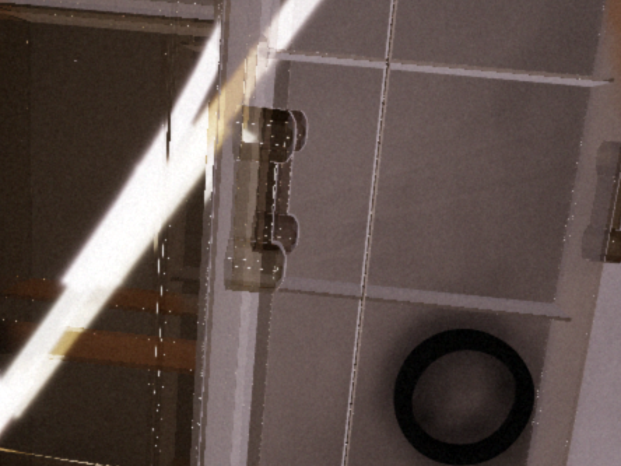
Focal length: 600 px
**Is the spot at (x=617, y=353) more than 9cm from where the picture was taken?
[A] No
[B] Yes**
B

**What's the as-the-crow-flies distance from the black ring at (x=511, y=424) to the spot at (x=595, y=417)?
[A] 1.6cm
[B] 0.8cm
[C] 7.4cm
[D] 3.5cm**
D

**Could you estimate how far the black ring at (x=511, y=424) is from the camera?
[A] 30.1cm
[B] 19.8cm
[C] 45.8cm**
B

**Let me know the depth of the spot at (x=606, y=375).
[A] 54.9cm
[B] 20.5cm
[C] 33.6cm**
B

